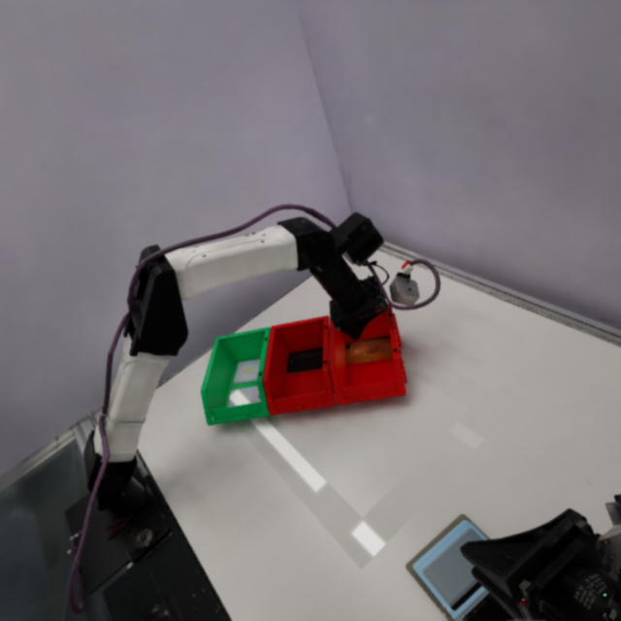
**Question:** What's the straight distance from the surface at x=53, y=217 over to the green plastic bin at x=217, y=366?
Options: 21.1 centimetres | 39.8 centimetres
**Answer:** 39.8 centimetres

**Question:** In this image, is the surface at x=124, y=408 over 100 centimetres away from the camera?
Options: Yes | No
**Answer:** No

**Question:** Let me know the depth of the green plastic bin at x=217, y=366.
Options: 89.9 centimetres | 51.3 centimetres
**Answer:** 89.9 centimetres

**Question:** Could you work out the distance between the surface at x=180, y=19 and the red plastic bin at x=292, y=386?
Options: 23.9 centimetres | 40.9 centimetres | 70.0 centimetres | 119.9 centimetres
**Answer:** 70.0 centimetres

